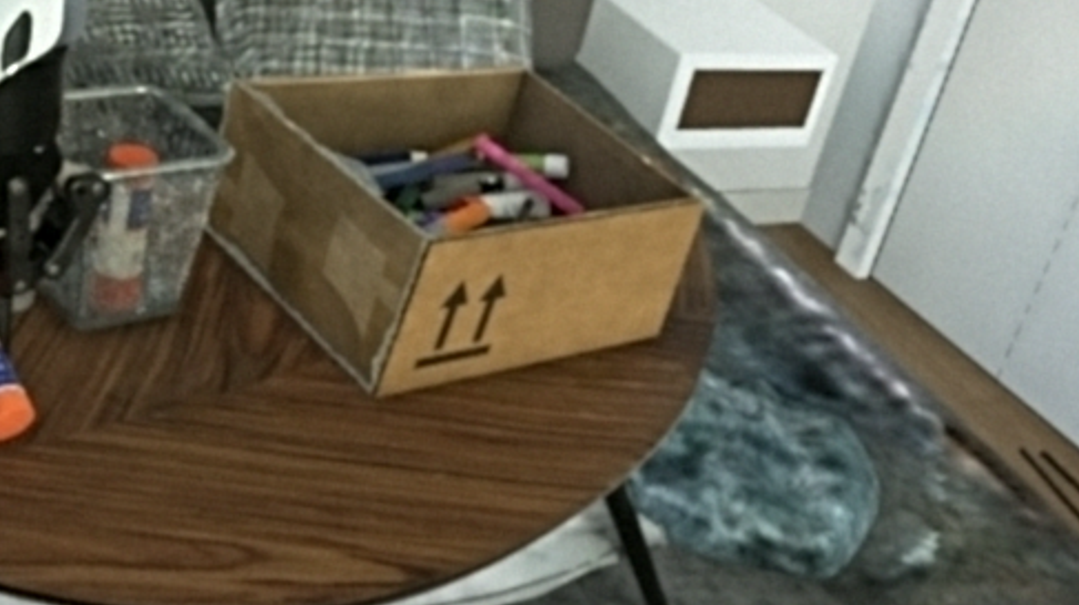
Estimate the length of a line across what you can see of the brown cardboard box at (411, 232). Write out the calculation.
Real size ≈ 30.3 cm
Endpoints: (217, 240), (700, 221)
Size in the image = √((700 - 217)² + (240 - 221)²) = 483 px
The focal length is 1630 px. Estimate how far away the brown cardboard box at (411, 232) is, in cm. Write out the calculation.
Distance from the camera = focal length × real size / size in the image = 1630 × 30.3 / 483 = 102.3 cm
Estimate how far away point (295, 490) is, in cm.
83.7
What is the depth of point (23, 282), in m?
0.816
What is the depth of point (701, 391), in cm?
183.3
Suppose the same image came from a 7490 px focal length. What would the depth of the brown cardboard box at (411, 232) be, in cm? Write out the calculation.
Distance from the camera = focal length × real size / size in the image = 7490 × 30.3 / 483 = 469.9 cm
